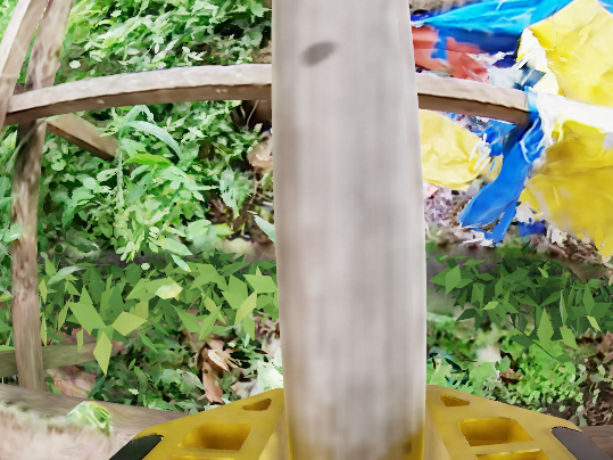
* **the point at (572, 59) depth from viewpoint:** 0.708 meters
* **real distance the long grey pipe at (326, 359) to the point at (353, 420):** 0.011 meters
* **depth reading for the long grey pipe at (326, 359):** 0.063 meters
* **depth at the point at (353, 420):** 0.062 meters
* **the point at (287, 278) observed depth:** 0.069 meters
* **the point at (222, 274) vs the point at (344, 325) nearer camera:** the point at (344, 325)
